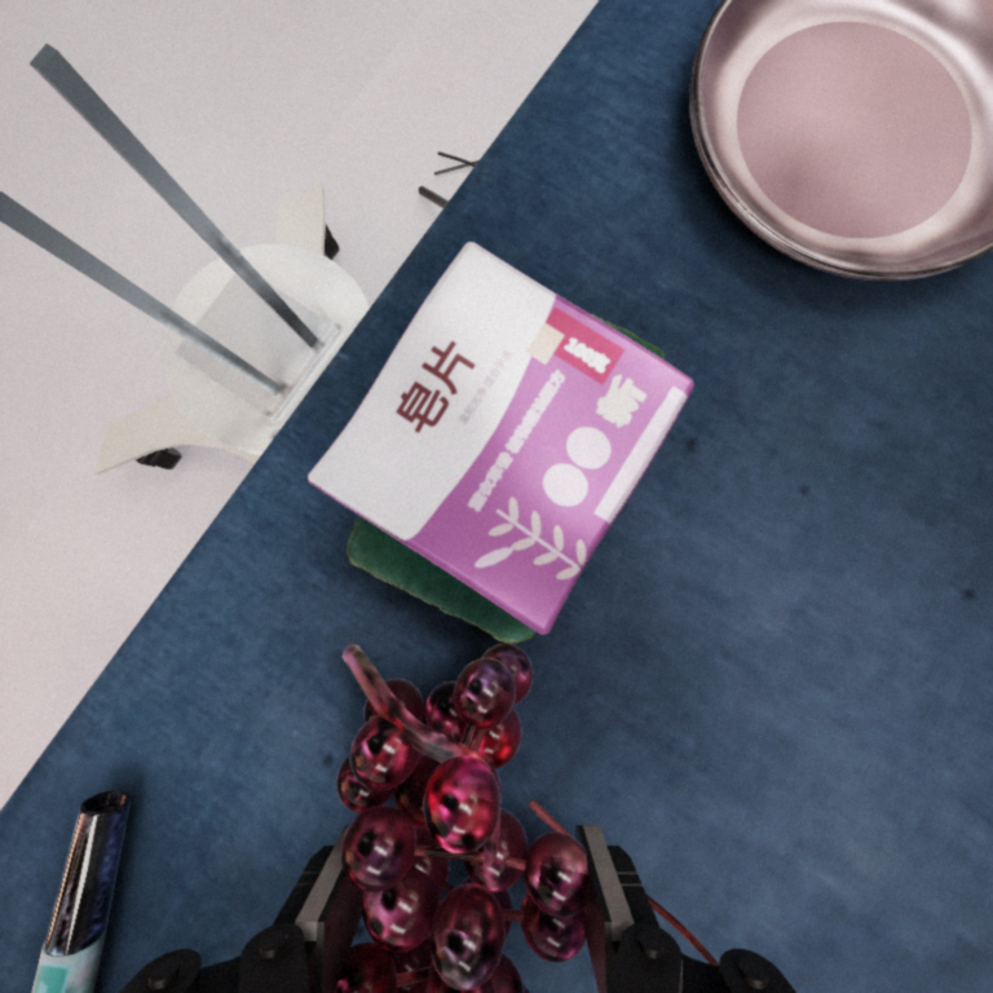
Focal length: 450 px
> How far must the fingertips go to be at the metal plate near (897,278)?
About 24.5 cm
